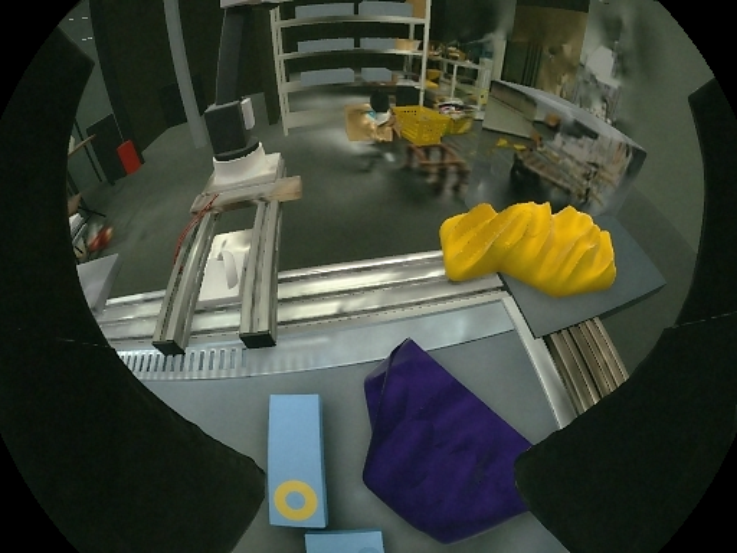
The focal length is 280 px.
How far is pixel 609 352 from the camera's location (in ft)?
0.795

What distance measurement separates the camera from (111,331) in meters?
0.251

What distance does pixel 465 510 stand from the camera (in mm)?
148

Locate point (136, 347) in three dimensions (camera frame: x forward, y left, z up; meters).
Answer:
(0.241, 0.280, -0.086)

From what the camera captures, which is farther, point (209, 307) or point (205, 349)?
point (209, 307)

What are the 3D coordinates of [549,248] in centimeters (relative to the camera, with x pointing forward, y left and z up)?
(29.6, -22.8, 3.5)

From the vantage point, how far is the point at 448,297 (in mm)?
304

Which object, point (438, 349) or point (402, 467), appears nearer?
point (402, 467)

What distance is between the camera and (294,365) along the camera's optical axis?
23.6 cm

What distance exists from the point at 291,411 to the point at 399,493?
107mm

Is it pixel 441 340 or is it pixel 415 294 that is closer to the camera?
pixel 441 340

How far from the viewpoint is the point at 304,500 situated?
15.0cm

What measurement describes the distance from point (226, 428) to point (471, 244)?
30.9cm

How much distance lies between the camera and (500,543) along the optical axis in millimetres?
129

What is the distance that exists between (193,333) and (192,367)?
0.051 m

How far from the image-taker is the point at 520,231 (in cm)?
28.9
